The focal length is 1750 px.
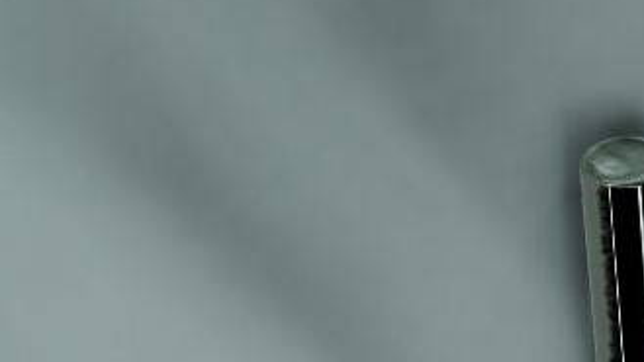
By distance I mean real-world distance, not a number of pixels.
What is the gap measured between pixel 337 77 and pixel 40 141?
0.042 metres

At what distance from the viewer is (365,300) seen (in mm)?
271

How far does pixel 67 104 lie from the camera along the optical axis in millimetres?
243

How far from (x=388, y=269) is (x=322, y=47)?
0.135ft

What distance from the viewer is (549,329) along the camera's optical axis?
0.280 meters

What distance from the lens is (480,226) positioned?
0.873ft

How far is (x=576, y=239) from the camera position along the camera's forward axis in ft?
0.888

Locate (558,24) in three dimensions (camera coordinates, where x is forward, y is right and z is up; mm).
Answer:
(248, 34, 22)

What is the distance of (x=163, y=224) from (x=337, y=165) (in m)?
0.027

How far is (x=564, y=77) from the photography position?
253 mm

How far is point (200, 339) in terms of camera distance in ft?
0.885

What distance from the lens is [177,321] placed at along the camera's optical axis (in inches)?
10.51

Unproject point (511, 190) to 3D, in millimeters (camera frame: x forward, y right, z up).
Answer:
(263, 29, -1)

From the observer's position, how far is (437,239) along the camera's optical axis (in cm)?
26.6

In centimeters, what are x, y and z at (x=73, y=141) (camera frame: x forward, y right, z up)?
(24.7, -3.4, 0.5)

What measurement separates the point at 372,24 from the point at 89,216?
0.049m
